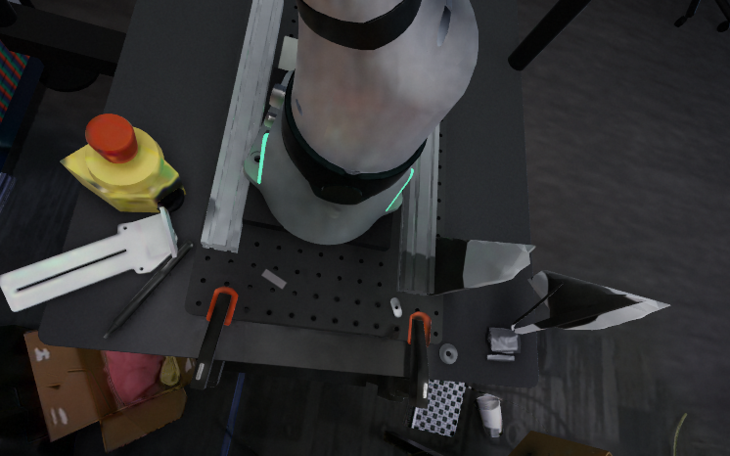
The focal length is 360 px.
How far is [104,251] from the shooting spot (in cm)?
35.3

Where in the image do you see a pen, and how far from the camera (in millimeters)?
(155, 283), 354 millimeters

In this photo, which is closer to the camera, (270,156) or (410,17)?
(410,17)

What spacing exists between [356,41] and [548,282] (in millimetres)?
312

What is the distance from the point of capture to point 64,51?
44.3cm

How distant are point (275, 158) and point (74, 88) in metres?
1.370

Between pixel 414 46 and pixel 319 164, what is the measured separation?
4.33 inches

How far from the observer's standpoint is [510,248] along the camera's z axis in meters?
0.319

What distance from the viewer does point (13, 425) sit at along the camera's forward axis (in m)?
0.726

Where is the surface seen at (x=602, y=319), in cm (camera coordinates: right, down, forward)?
(20.6, 8.3, 33.3)

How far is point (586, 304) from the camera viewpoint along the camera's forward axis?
33.1 centimetres

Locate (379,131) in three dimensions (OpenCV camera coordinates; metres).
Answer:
(0.007, -0.058, 0.228)

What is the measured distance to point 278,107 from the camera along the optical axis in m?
0.380

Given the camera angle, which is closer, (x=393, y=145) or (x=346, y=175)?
(x=393, y=145)

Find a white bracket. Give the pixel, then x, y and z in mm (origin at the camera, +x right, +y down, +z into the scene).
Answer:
[155, 232], at (-237, 5, 376)

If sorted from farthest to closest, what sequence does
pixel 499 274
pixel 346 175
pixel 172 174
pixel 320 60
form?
1. pixel 172 174
2. pixel 499 274
3. pixel 346 175
4. pixel 320 60

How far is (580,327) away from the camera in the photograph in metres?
0.355

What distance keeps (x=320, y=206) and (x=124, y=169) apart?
7.65 inches

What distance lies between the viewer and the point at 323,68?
20.2cm

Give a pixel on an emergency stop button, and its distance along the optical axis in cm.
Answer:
(121, 150), 30.9 cm
